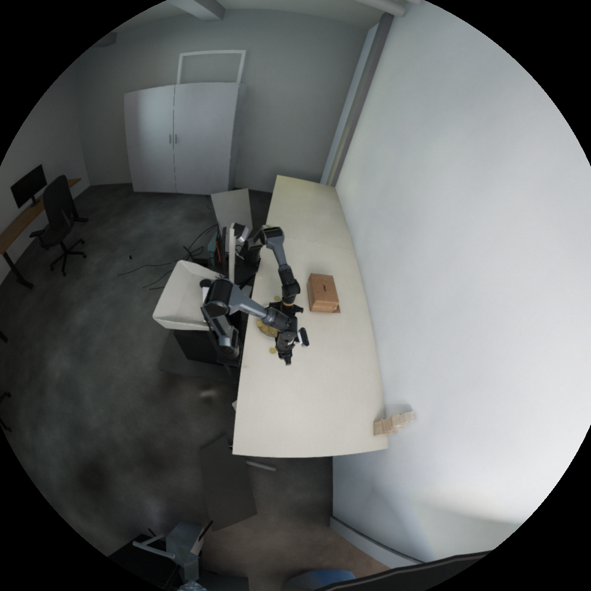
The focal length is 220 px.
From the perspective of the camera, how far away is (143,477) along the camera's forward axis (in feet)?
3.024

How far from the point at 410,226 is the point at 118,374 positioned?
2273 mm

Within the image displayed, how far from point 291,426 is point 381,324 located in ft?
2.288

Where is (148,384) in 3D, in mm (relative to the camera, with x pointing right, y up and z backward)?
(-1145, -691, -1374)

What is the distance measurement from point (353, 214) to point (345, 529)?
2.344 meters

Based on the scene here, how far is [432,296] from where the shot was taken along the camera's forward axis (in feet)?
2.520

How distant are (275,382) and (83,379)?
1.765m

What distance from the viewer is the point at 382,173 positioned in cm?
126.6

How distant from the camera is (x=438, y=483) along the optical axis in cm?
46.0

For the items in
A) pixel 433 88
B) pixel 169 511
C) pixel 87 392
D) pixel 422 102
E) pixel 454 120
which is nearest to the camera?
pixel 454 120

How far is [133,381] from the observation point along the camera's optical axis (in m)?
1.345

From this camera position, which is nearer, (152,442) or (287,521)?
(287,521)

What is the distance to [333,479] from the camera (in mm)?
1226

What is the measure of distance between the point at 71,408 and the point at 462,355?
254.6cm

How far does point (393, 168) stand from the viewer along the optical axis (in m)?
1.123

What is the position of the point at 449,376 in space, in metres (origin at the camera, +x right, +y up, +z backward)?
(0.531, -0.277, -0.602)

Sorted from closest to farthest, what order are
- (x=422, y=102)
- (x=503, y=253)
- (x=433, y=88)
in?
(x=503, y=253) → (x=433, y=88) → (x=422, y=102)

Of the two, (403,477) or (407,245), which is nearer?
(403,477)

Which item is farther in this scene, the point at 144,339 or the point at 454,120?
the point at 144,339

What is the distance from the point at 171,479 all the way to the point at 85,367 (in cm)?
119.2

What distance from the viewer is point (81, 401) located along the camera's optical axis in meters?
1.062

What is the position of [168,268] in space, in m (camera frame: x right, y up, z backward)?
(-1.354, 0.293, -2.101)

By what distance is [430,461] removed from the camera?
542mm
